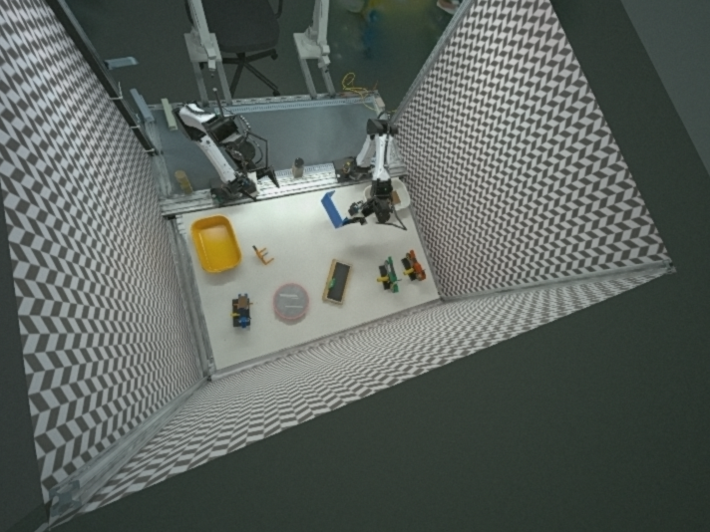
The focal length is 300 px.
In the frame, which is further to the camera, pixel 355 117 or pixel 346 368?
pixel 355 117

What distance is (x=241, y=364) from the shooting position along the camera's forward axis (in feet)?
4.237

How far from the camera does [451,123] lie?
130.2 centimetres

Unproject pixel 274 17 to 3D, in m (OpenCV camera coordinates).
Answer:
(-0.545, -1.679, 1.998)

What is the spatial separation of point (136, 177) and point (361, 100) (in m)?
1.233

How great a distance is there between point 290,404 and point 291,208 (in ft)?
3.533

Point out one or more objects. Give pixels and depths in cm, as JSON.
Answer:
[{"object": "round platform", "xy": [285, 298], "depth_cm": 135.5}, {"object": "yellow tray", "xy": [216, 238], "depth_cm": 134.2}]

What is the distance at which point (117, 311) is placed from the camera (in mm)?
649

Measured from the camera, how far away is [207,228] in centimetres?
133.9

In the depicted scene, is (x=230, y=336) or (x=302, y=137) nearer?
(x=230, y=336)

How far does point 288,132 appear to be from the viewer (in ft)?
5.100

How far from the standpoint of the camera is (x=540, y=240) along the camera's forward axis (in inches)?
41.66

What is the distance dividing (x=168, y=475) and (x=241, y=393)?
0.436 metres

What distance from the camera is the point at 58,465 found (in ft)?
1.265

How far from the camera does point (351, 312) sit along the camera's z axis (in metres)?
1.454

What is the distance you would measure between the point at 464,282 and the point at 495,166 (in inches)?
22.26

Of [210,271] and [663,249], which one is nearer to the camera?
[663,249]

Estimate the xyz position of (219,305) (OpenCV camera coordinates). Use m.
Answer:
(-0.582, 0.169, 1.294)
